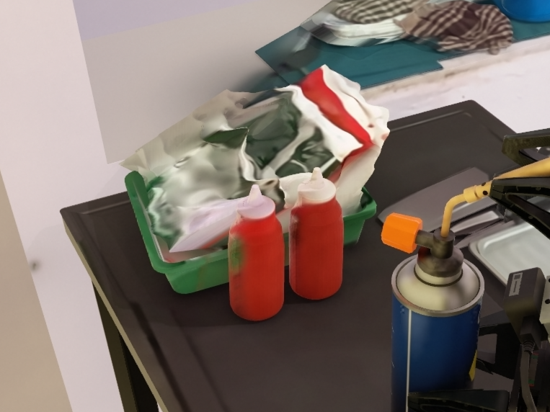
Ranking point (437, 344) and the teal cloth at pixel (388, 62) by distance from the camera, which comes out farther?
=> teal cloth at pixel (388, 62)
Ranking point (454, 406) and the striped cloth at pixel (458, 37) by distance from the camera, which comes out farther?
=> striped cloth at pixel (458, 37)
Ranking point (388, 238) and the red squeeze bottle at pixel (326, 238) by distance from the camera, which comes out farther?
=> red squeeze bottle at pixel (326, 238)
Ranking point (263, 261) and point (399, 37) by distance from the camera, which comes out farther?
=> point (399, 37)
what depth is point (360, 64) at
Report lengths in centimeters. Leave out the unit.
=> 124.2
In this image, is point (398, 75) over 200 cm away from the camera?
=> Nope
